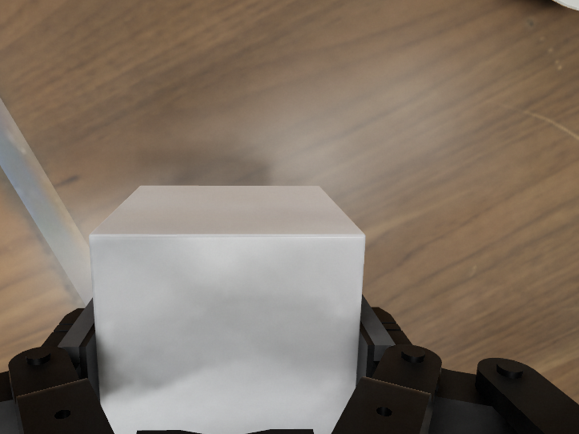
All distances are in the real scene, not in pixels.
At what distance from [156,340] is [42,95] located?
14.0 centimetres

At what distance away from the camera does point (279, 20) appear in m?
0.210

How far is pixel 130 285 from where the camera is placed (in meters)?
0.116

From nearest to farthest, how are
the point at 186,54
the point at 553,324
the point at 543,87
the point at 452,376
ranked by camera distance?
the point at 452,376 < the point at 186,54 < the point at 543,87 < the point at 553,324

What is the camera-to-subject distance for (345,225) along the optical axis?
0.127m

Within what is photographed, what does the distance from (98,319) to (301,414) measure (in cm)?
5.7

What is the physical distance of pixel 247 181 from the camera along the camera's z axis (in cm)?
22.5

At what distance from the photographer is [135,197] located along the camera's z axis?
0.154 metres

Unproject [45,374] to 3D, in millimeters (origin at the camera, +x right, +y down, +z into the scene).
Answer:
(-50, 32, 97)

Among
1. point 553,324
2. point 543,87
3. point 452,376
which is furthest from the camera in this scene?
point 553,324

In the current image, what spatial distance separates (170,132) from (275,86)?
0.165 feet

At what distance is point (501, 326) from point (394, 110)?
12.2 cm

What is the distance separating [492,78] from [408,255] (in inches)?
3.43

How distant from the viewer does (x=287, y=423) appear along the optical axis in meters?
0.130

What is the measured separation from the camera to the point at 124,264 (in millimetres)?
115

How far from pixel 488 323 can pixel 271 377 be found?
16.7 cm

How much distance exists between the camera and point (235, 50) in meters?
0.210

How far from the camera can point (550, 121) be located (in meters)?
0.234

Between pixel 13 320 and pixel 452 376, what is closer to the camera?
pixel 452 376

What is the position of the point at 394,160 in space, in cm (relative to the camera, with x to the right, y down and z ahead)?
(4.7, -2.6, 23.0)

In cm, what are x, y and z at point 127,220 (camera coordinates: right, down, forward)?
(-4.2, 0.1, 12.6)

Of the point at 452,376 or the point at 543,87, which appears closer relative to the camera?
the point at 452,376

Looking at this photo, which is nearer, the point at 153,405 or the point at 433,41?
the point at 153,405
